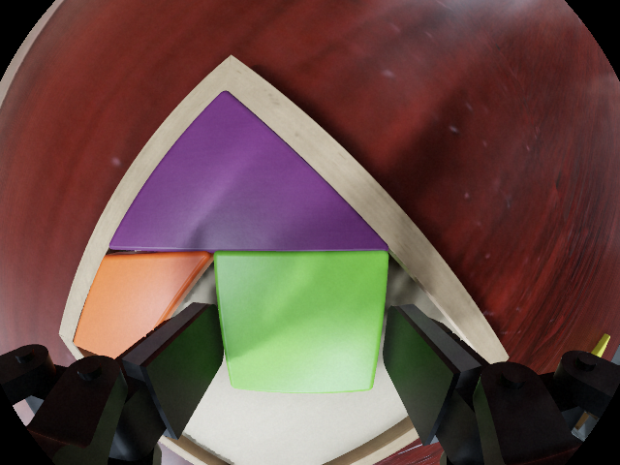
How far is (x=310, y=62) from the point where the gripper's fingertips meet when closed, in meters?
0.093

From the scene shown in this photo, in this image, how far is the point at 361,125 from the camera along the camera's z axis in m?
0.072

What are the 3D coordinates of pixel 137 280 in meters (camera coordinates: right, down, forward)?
(-0.057, 0.016, 0.063)

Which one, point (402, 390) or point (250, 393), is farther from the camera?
point (250, 393)

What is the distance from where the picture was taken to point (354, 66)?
0.070 meters

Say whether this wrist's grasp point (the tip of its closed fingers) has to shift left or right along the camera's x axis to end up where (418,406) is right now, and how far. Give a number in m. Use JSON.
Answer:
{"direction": "right", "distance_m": 0.027}

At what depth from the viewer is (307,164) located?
6.1cm

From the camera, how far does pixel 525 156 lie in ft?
0.237

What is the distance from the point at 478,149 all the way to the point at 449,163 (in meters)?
0.017

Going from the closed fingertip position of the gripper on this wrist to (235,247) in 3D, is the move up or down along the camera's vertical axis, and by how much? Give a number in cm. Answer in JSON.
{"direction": "up", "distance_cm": 2.8}

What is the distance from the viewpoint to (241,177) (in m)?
0.061

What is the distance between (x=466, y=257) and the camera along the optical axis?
0.076 m

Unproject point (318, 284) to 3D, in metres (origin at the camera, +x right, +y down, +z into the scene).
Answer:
(0.002, 0.014, 0.063)

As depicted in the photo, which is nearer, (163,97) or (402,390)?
(402,390)

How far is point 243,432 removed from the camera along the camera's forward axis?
7.9 cm

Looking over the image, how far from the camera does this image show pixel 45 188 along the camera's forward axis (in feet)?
0.242

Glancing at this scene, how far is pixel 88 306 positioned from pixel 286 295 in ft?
0.282

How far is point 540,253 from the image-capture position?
7.6 centimetres

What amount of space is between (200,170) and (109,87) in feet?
0.275

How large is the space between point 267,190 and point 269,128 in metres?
0.017

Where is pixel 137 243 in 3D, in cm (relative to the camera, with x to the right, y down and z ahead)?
(-5.6, 0.4, 6.2)

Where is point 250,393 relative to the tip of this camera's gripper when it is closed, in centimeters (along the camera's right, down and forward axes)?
(-2.1, 3.2, 1.2)

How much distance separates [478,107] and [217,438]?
0.192 meters

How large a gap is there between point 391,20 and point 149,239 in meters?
0.125
